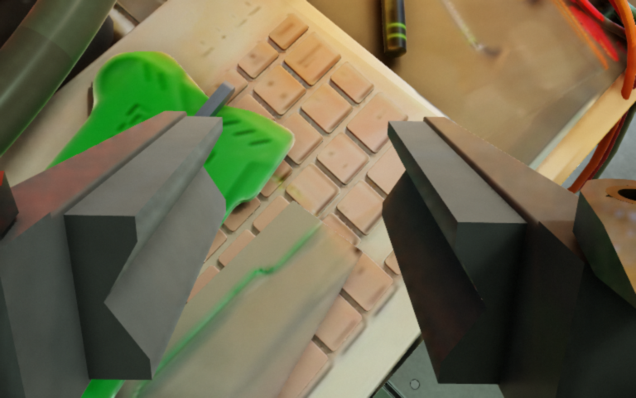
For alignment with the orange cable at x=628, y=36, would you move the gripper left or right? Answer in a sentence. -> Aligning the TCP with the orange cable at x=628, y=36 requires a shift to the right.
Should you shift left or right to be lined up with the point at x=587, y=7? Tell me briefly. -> Measured against the claw, the point at x=587, y=7 lies right.
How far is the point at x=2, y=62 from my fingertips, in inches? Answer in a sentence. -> The separation between the fingertips and the point at x=2, y=62 measures 3.8 in.
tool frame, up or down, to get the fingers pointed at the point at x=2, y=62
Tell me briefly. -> It's up in the gripper's frame.
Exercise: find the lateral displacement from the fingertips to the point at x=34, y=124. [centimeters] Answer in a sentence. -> The sideways correction needed to align the end effector with the point at x=34, y=124 is 9.4 cm to the left.
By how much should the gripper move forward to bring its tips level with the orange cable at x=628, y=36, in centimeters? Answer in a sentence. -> Looking down the gripper's axis, the fingertips are behind the orange cable at x=628, y=36 by 11.1 cm.
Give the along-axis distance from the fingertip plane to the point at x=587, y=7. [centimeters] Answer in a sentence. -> For the fingertips to be even with the point at x=587, y=7, the arm must advance 12.8 cm.
